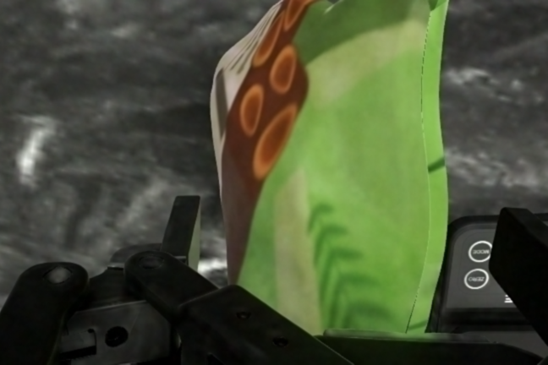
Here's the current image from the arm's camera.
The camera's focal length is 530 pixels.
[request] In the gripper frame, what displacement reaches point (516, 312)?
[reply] It's 142 mm to the right, 128 mm down and 132 mm forward.
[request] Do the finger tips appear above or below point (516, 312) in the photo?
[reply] In the photo, the finger tips are above point (516, 312).
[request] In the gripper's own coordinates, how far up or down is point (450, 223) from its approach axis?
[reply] Go 72 mm down.
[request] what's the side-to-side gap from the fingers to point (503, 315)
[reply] Around 135 mm to the right.
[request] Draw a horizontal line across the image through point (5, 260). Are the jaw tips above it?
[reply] Yes.
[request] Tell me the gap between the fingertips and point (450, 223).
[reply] I estimate 187 mm.
